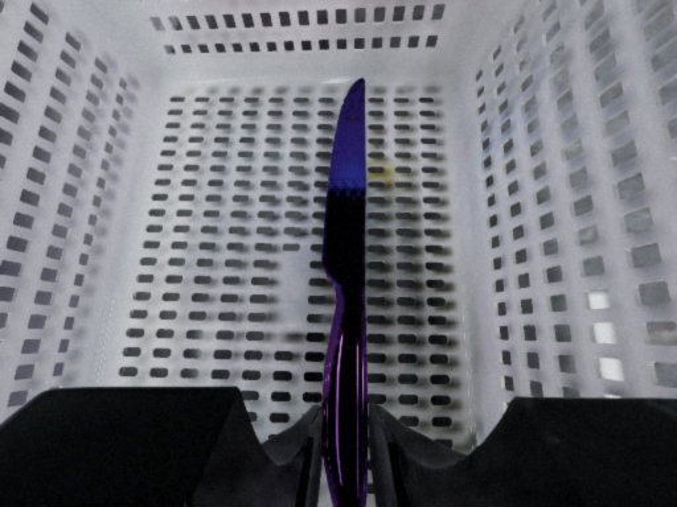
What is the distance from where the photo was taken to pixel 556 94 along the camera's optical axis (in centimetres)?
11.0

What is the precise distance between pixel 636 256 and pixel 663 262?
0.114 metres

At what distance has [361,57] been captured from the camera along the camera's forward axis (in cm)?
17.2

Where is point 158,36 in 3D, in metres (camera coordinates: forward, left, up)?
(0.167, 0.104, 0.126)

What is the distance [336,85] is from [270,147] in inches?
2.32

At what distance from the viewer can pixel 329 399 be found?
0.123m

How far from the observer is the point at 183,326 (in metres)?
0.151

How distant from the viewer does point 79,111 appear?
146mm

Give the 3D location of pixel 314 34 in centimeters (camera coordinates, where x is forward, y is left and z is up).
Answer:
(16.3, 1.4, 12.4)

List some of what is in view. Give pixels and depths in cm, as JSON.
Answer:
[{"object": "white basket", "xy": [127, 218], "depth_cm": 16.4}, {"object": "dark purple knife", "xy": [341, 200], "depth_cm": 14.9}]

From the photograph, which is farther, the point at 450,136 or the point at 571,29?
the point at 450,136

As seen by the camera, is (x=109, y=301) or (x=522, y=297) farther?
(x=109, y=301)

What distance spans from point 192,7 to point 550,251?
0.235 m

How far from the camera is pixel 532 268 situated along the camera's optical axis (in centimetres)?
11.5

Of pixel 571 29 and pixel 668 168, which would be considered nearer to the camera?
pixel 668 168

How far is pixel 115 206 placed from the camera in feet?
0.526

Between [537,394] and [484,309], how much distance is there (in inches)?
2.04

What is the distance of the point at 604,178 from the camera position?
0.300 ft
